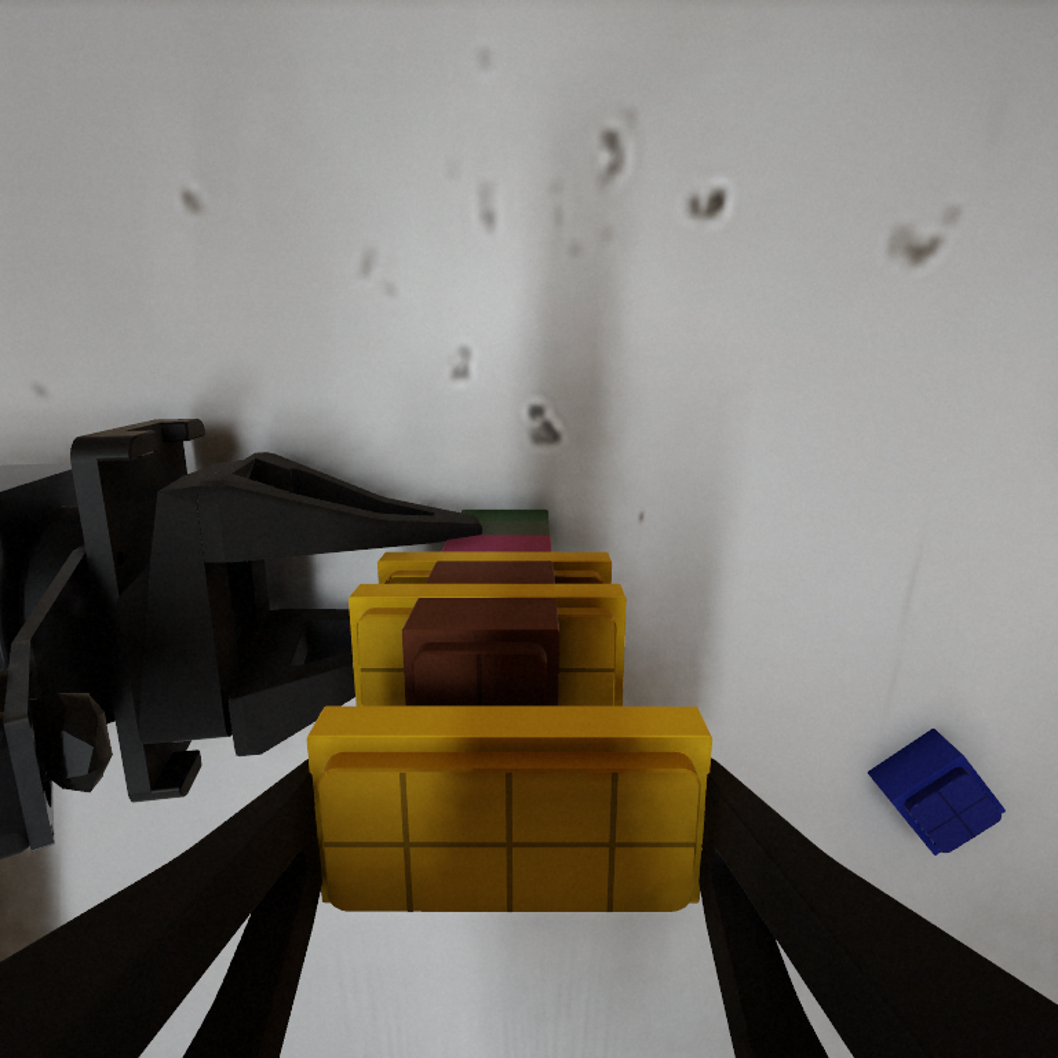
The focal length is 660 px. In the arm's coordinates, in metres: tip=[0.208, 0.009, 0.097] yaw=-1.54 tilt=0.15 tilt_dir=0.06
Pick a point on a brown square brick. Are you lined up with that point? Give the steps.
Brown square brick: at (447, 569)
Spot straight below the gripper: (514, 730)
Error right in the image ≈ -0.018 m
Error up in the image ≈ 0.020 m
Image right, in the arm's axes = (cos(yaw), sin(yaw)) = (cos(-1.54), sin(-1.54)) = (0.031, -1.000)
Image up, in the arm's axes = (-sin(yaw), cos(yaw)) = (1.000, 0.031)
Move = error right × image right + error up × image up = -0.018 × (0.031, -1.000) + 0.020 × (1.000, 0.031) = (0.019, 0.019) m
Target = tip + move = (0.208, 0.009) + (0.019, 0.019) = (0.227, 0.028) m
Distance to move = √(0.019² + 0.019²) = 0.027 m
Lined up (within 0.02 m)? 0.027 ≥ 0.02, so no
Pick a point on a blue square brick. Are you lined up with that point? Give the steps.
Blue square brick: at (931, 781)
Spot straight below the gripper: (514, 730)
Error right in the image ≈ 0.155 m
Error up in the image ≈ -0.082 m
Image right, in the arm's axes = (cos(yaw), sin(yaw)) = (cos(-1.54), sin(-1.54)) = (0.031, -1.000)
Image up, in the arm's axes = (-sin(yaw), cos(yaw)) = (1.000, 0.031)
Move = error right × image right + error up × image up = 0.155 × (0.031, -1.000) + (-0.082) × (1.000, 0.031) = (-0.077, -0.158) m
Target = tip + move = (0.208, 0.009) + (-0.077, -0.158) = (0.131, -0.149) m
Distance to move = √((-0.077)² + (-0.158)²) = 0.176 m
Lined up (within 0.02 m)? 0.176 ≥ 0.02, so no
